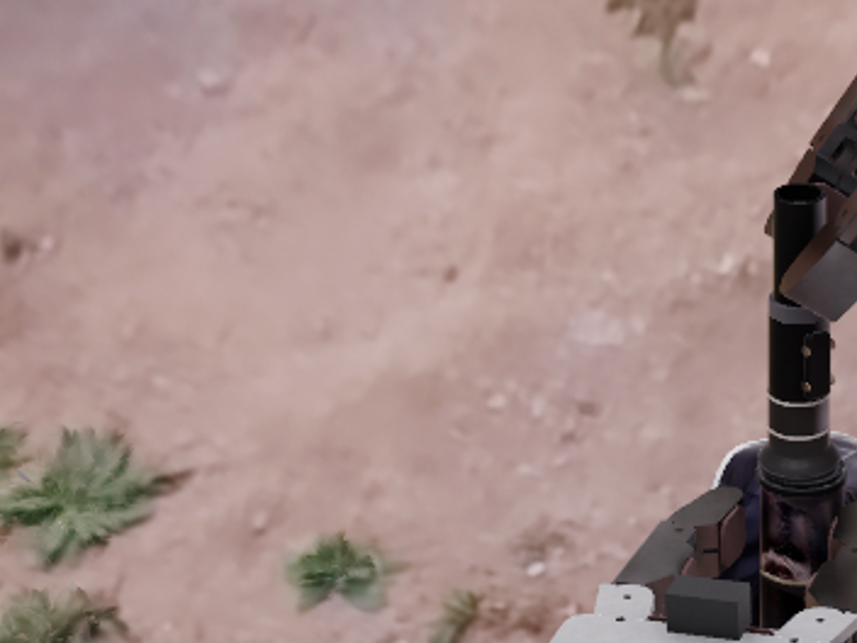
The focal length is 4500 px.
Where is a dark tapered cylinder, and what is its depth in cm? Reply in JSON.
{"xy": [816, 451], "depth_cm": 248.1}
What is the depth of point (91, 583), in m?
3.904
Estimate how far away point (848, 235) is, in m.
2.364
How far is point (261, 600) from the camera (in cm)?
384.1
